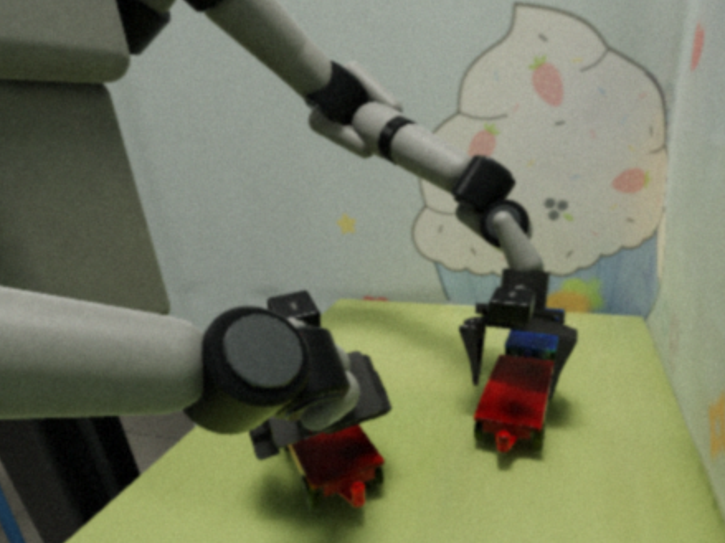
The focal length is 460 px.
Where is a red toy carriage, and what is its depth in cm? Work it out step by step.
Position in the image: (514, 398)
Edge pixels: (480, 398), (546, 409)
Span in pixels = sqrt((546 - 480)^2 + (409 - 398)^2) = 67 px
Physical span: about 7.6 cm
Depth = focal length * physical span / span in pixels = 460 * 7.6 / 67 = 52.2 cm
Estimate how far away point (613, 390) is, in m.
0.634
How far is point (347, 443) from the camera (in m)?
0.486
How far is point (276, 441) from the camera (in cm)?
40.6
